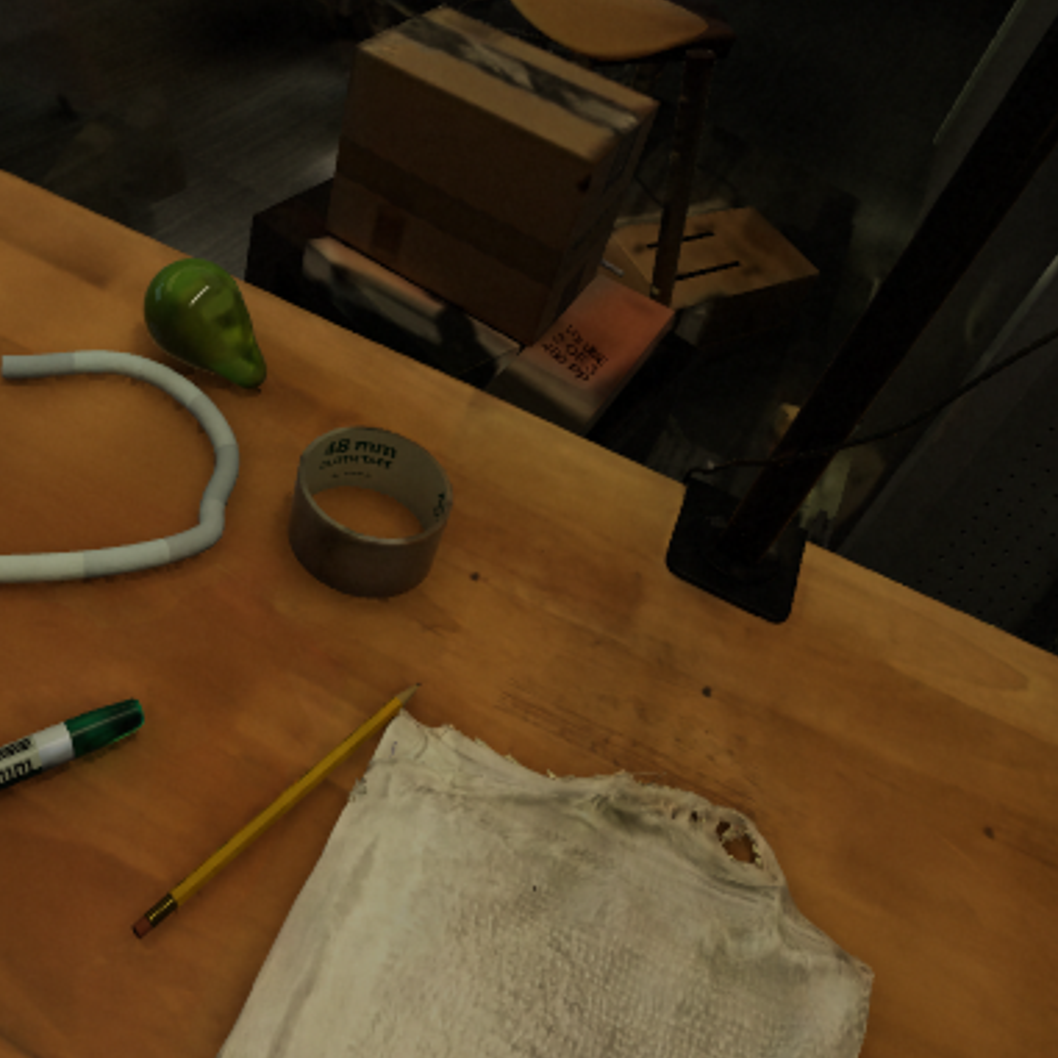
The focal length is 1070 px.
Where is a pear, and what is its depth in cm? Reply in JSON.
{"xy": [206, 312], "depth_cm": 65.3}
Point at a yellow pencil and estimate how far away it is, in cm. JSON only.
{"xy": [154, 920], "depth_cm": 43.5}
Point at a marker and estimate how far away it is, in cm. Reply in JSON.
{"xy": [37, 748], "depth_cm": 46.7}
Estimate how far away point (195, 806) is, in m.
0.480
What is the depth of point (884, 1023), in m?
0.469
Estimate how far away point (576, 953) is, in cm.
45.0
